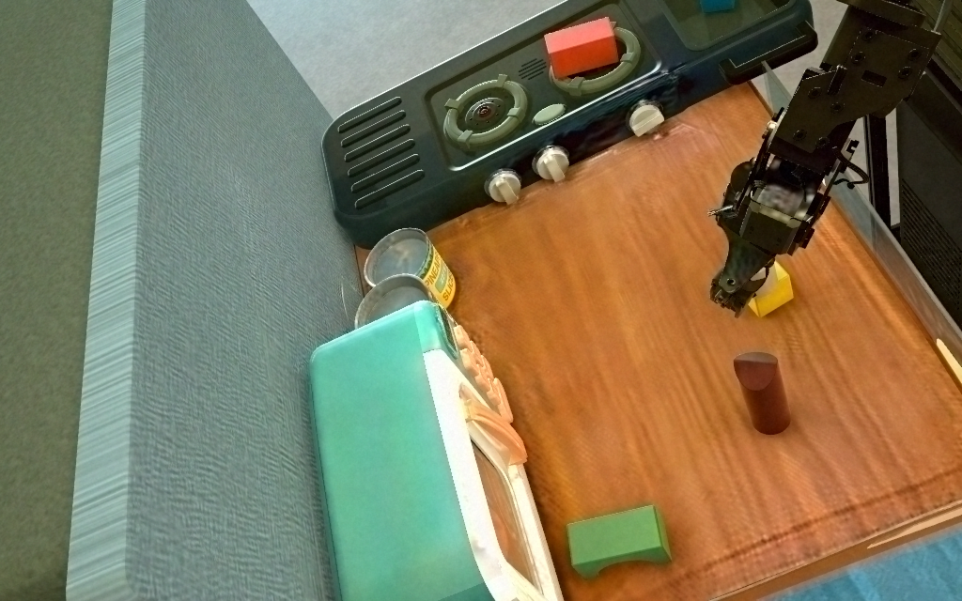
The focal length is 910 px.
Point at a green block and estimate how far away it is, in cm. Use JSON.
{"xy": [605, 550], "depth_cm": 59.4}
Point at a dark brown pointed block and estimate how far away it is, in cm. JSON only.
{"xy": [763, 376], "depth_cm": 57.5}
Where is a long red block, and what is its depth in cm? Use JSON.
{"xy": [595, 42], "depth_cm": 81.3}
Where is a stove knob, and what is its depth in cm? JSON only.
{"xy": [644, 123], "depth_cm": 80.9}
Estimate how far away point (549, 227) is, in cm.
81.2
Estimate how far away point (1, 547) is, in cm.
41.7
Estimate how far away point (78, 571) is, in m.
0.376
